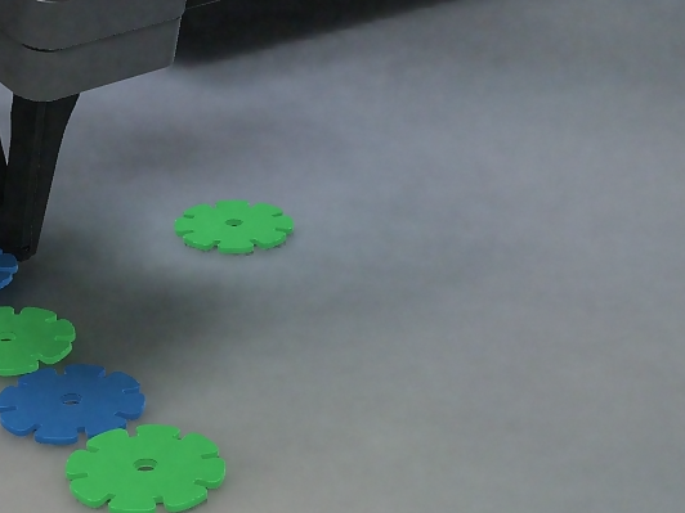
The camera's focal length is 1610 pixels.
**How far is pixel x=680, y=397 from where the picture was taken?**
That's 37.2 centimeters.

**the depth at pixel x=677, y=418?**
The depth is 36.3 centimeters.

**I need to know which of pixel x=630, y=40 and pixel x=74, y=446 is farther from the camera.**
Pixel x=630, y=40, by depth.

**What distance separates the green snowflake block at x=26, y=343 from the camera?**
Around 38.5 centimeters.

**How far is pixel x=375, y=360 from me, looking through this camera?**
Its depth is about 38.5 centimeters.

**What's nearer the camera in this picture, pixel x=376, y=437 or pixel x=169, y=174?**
Going with pixel x=376, y=437.

